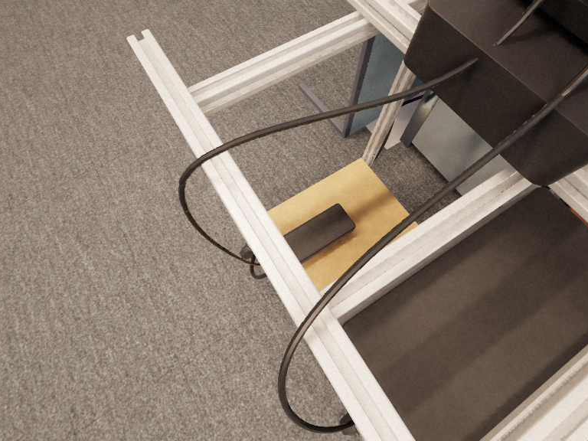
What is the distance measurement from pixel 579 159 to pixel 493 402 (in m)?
0.179

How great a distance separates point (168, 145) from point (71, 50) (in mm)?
567

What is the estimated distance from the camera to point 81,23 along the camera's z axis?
99.2cm

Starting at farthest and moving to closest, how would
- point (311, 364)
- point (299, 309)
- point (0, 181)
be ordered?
point (0, 181), point (311, 364), point (299, 309)

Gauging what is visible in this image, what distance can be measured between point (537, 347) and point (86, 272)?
0.845 metres

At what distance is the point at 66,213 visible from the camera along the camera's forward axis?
72.8cm

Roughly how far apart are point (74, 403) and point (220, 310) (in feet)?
1.154

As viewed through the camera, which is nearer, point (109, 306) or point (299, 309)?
point (299, 309)

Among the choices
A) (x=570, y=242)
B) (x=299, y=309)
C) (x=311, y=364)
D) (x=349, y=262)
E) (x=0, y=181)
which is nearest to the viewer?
(x=299, y=309)

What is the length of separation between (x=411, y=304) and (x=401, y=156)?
655 mm

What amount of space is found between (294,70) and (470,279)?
245 millimetres

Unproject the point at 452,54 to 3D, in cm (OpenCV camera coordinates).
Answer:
(9.9, -10.4, 17.3)

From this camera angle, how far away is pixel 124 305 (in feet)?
2.119

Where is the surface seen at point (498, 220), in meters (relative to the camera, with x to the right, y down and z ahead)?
(0.191, 0.000, 0.258)

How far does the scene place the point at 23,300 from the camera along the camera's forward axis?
2.127 feet

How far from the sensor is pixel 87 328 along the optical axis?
2.059ft

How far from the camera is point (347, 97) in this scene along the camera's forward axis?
87.2 centimetres

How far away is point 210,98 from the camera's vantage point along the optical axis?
0.227 meters

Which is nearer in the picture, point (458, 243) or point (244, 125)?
point (458, 243)

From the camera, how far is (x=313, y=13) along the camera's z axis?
3.321ft

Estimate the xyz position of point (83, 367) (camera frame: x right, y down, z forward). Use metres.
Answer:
(-0.472, 0.329, 0.599)

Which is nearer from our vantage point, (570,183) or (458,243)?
(570,183)

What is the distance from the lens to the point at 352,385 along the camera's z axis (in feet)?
0.457
